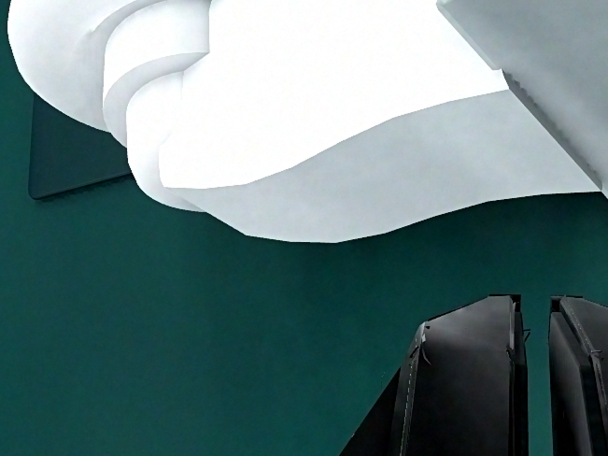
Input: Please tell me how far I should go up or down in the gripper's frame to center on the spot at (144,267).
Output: Move 8.5 cm down.
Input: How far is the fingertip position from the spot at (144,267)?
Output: I estimate 20.3 cm.
